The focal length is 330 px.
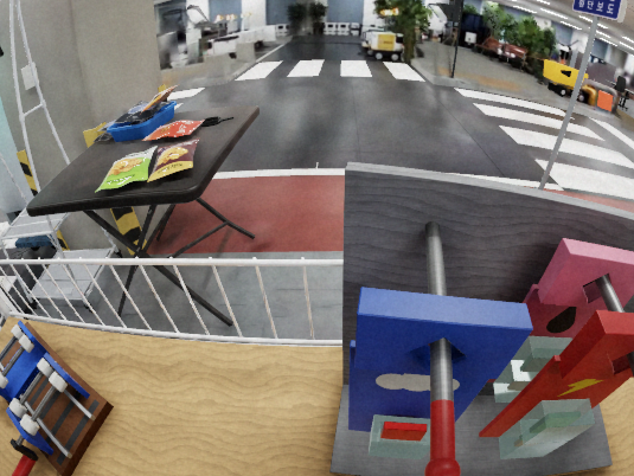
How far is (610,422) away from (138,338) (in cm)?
36.2

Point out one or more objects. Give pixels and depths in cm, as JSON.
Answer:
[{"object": "blue toy chassis", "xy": [25, 371], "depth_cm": 18.0}, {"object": "red panel", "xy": [565, 396], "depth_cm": 8.6}, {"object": "track", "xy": [65, 407], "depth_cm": 16.9}]

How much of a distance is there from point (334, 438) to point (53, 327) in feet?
0.890

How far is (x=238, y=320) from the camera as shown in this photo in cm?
139.6

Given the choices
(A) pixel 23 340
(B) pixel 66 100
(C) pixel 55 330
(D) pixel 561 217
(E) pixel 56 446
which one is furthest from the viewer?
(B) pixel 66 100

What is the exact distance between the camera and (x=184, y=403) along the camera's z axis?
0.188 metres

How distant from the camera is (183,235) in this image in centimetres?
190.1

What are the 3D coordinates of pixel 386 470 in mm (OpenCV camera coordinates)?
(33, 124, 143)

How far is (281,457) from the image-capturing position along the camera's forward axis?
0.523 ft

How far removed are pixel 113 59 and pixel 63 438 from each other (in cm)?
182.0

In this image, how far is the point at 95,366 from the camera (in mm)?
208

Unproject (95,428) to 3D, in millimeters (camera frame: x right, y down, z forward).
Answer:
(-156, 119, 165)

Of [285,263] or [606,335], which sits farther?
[285,263]

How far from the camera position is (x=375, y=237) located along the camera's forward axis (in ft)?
0.374

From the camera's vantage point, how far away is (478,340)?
0.215 feet

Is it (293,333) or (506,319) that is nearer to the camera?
(506,319)

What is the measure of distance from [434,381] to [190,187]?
2.886 feet

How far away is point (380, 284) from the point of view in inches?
5.03
